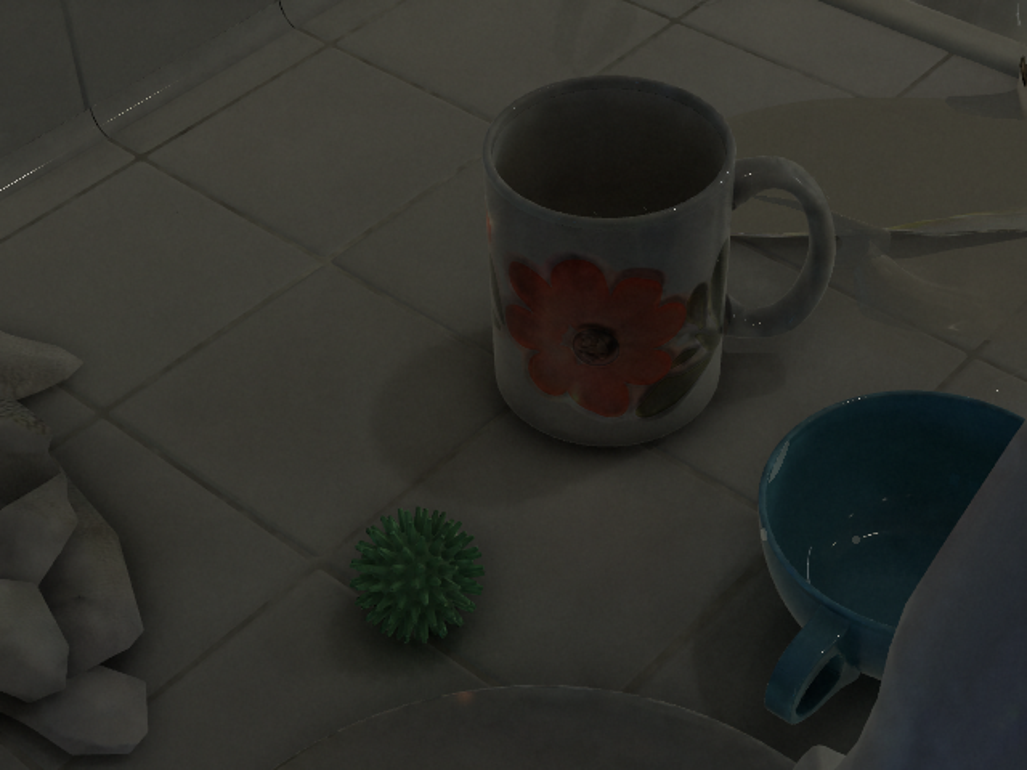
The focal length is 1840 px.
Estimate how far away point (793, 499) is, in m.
0.581
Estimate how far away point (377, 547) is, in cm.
57.8
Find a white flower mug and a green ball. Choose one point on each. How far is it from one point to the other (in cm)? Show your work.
White flower mug: at (618, 254), depth: about 58.0 cm
Green ball: at (422, 552), depth: about 56.3 cm
Offset across the image: about 11.1 cm
Depth offset = 58.0 - 56.3 = 1.7 cm
Total distance = sqrt(offset across the image^2 + depth offset^2) = sqrt(11.1^2 + 1.7^2) = 11.2 cm
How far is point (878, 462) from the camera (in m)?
0.594
